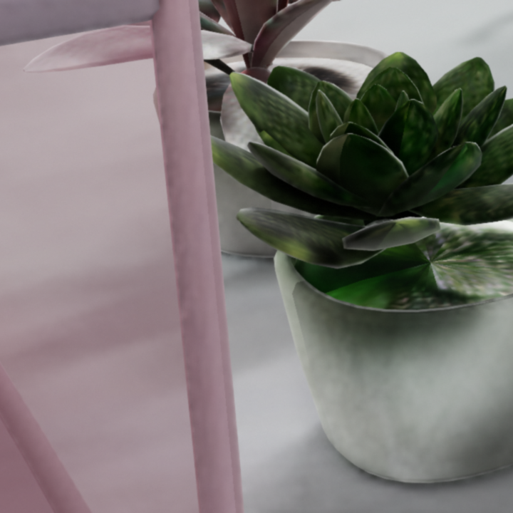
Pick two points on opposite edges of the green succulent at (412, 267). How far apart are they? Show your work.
Actual size ~ 8.1 cm
Endpoints: (373, 69), (455, 480)
Apparent size = sqrt((455 - 373)**2 + (480 - 69)**2) = 419 px
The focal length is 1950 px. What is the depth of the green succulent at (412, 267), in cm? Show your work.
Depth = focal length * actual size / apparent size = 1950 * 8.1 / 419 = 37.7 cm
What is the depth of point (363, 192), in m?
0.362
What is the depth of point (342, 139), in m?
0.350
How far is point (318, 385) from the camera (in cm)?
37.8
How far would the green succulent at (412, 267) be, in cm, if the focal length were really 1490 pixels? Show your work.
Depth = focal length * actual size / apparent size = 1490 * 8.1 / 419 = 28.8 cm
